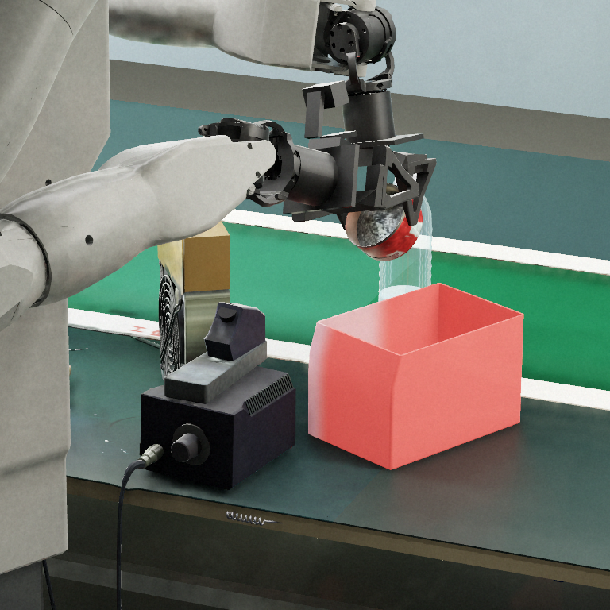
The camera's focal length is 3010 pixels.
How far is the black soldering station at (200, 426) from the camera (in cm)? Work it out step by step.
Real size ≈ 18.1 cm
Edge pixels: (140, 426), (295, 428)
Apparent size = √((295 − 140)² + (428 − 426)²) = 155 px
Depth = focal length × real size / apparent size = 3010 × 18.1 / 155 = 351.5 cm
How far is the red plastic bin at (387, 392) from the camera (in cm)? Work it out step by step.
Real size ≈ 25.8 cm
Edge pixels: (308, 410), (522, 341)
Apparent size = √((522 − 308)² + (410 − 341)²) = 225 px
Depth = focal length × real size / apparent size = 3010 × 25.8 / 225 = 345.1 cm
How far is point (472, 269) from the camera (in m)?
3.991
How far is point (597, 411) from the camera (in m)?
3.536
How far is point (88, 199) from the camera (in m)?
2.849
